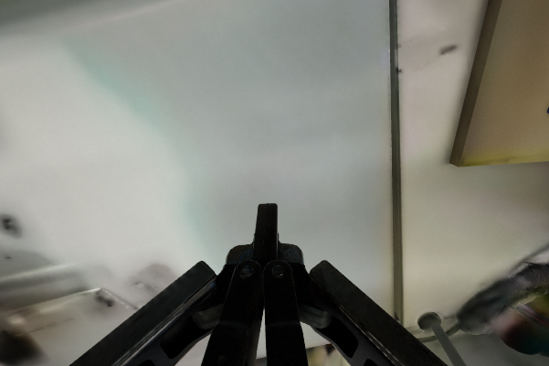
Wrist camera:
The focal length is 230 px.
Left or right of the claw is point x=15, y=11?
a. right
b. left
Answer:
b
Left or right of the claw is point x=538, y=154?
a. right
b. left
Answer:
a
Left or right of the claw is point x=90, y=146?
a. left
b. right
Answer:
a
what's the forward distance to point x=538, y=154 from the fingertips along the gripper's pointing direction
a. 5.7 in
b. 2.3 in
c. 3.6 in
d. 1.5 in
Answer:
a
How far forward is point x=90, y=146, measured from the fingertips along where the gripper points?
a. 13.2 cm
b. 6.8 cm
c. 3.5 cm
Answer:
a
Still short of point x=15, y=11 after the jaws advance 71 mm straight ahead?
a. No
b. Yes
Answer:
b
